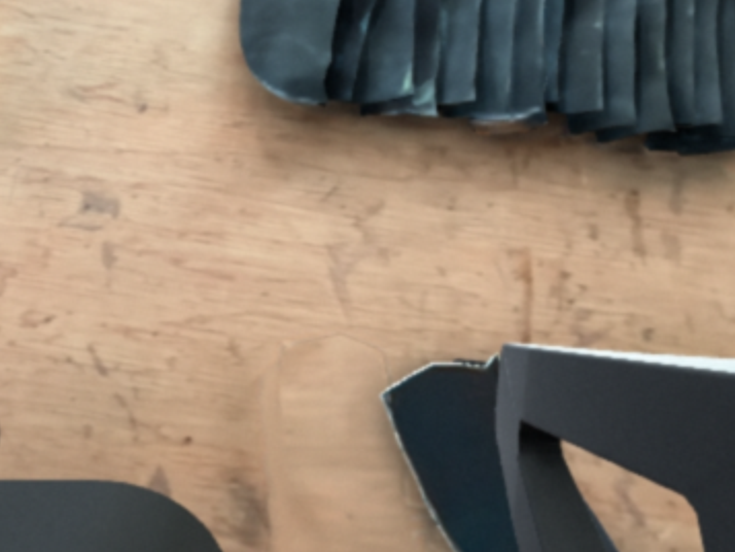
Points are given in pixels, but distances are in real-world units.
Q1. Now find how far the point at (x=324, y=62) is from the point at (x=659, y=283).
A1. 15.0 cm

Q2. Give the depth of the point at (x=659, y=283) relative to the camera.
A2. 28.4 cm

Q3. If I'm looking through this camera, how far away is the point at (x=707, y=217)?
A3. 29.6 cm

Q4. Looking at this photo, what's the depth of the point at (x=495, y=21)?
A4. 31.6 cm

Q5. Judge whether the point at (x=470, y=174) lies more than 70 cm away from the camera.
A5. no

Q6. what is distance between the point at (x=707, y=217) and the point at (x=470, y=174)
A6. 9.0 cm

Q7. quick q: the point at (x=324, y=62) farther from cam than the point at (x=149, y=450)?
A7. yes

